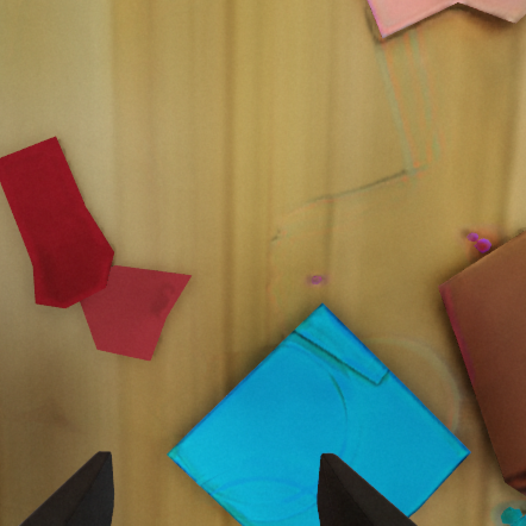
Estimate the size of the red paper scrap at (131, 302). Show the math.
True size ≈ 3.6 cm
Opposite edges: (121, 354), (139, 269)
Size in pixels = √((139 − 121)² + (354 − 269)²) = 87 px
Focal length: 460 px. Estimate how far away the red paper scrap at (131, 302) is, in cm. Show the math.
Distance = focal length × true size / size in pixels = 460 × 3.6 / 87 = 19.0 cm
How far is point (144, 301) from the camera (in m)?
0.187
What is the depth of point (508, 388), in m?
0.187
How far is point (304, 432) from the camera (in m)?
0.192
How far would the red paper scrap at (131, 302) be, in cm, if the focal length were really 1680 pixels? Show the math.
Distance = focal length × true size / size in pixels = 1680 × 3.6 / 87 = 69.5 cm
